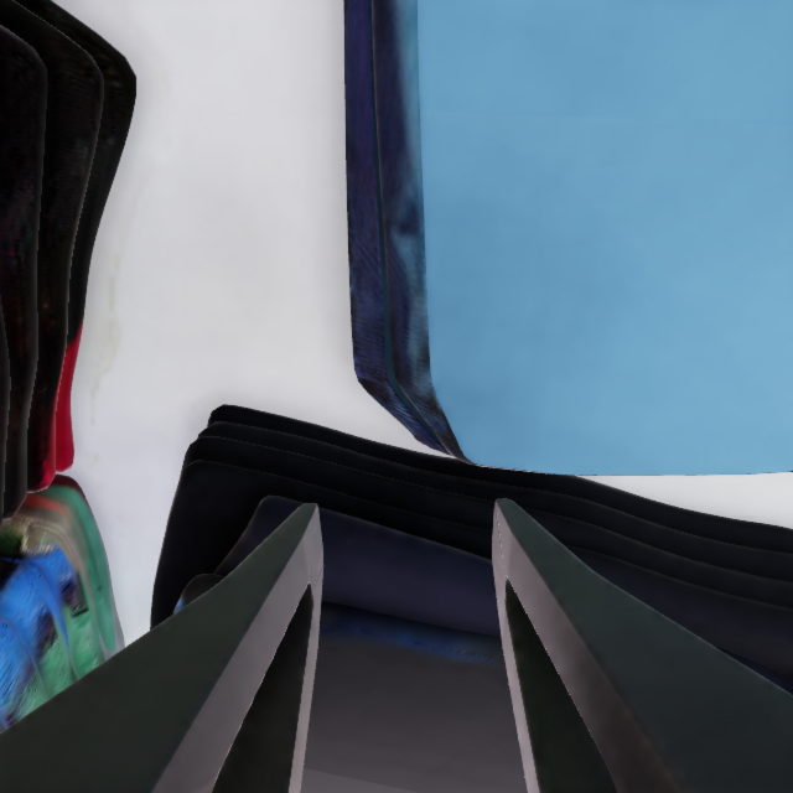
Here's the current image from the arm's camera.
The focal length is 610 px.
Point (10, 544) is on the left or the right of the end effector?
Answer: Left.
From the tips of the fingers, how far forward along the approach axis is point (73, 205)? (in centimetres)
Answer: 4.8 centimetres.
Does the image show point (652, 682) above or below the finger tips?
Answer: Below.
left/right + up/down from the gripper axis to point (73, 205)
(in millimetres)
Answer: Left 73 millimetres; up 50 millimetres.
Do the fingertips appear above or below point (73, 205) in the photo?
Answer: Below.
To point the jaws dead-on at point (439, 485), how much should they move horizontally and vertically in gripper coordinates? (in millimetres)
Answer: Right 12 millimetres; down 40 millimetres.
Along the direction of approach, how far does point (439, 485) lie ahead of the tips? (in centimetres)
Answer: 6.6 centimetres.
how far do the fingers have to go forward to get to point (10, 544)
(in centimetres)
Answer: 5.1 centimetres.
